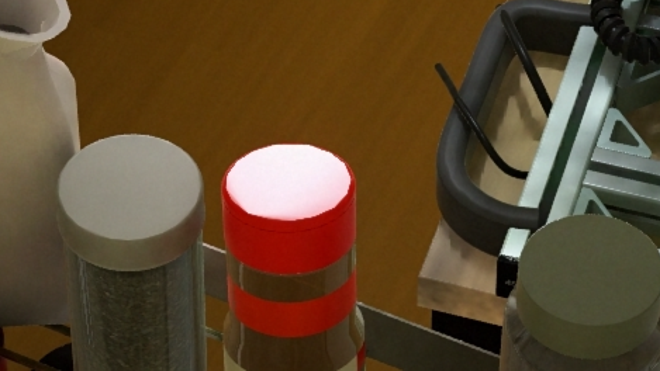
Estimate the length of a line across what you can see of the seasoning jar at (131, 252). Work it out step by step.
True span ≈ 4.2 cm
Endpoints: (63, 253), (202, 252)
Span in the image = √((202 − 63)² + (253 − 252)²) = 139 px
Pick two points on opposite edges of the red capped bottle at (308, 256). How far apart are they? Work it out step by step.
True span ≈ 3.8 cm
Endpoints: (226, 258), (355, 256)
Span in the image = √((355 − 226)² + (258 − 256)²) = 129 px
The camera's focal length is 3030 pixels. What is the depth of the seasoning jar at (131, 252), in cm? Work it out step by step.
Distance from the camera = focal length × true span / span in the image = 3030 × 4.2 / 139 = 91.6 cm
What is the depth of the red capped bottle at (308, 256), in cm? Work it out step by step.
Distance from the camera = focal length × true span / span in the image = 3030 × 3.8 / 129 = 89.3 cm
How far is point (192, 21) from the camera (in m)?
3.399
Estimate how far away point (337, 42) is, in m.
3.383
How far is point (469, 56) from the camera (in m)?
3.374
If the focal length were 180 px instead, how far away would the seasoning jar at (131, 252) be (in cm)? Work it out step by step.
Distance from the camera = focal length × true span / span in the image = 180 × 4.2 / 139 = 5.4 cm
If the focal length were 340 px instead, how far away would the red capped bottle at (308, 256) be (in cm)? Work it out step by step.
Distance from the camera = focal length × true span / span in the image = 340 × 3.8 / 129 = 10.0 cm
